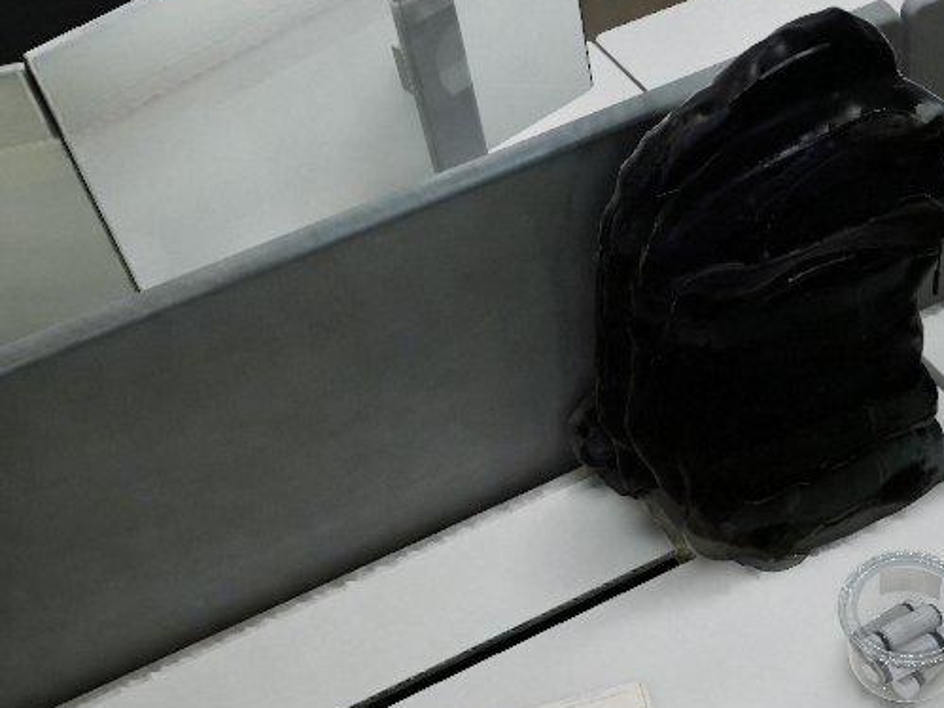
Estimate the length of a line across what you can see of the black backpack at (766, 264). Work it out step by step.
Actual size ≈ 52.1 cm
Endpoints: (760, 571), (772, 32)
Size in the image = √((772 - 760)² + (571 - 32)²) = 539 px
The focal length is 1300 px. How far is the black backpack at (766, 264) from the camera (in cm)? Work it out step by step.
Distance from the camera = focal length × actual size / size in the image = 1300 × 52.1 / 539 = 125.7 cm
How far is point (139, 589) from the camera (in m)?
1.26
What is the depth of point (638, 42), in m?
2.02
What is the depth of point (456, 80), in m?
1.46
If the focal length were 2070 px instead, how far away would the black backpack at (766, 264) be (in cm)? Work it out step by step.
Distance from the camera = focal length × actual size / size in the image = 2070 × 52.1 / 539 = 200.1 cm
